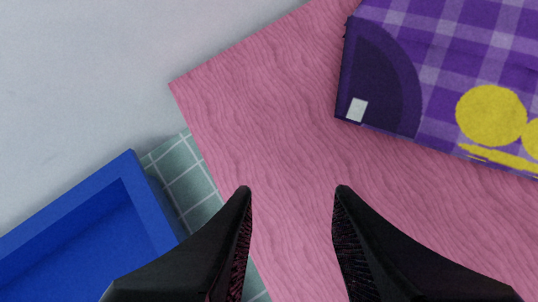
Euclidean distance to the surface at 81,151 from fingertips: 10.6 inches
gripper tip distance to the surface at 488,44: 8.3 inches
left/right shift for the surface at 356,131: Right: 2.3 inches
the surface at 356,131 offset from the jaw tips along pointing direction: 4.4 inches
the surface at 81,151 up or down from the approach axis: Down
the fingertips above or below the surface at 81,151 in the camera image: Below
